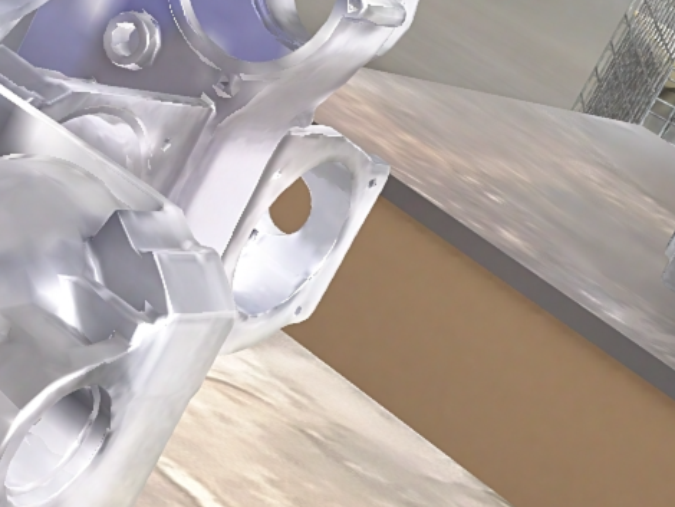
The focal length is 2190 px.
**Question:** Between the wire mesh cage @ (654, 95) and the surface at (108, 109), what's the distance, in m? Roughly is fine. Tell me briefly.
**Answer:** About 2.3 m apart.

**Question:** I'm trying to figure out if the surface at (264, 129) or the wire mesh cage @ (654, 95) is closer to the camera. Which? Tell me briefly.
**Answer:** the surface at (264, 129)

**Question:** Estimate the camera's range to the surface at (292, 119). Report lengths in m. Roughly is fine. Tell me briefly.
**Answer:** Roughly 1.3 m from the viewpoint.

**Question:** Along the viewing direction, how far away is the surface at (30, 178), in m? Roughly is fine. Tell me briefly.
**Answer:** Roughly 1.0 m.

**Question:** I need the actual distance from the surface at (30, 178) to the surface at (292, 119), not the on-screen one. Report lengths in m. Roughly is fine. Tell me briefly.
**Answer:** 0.3 m

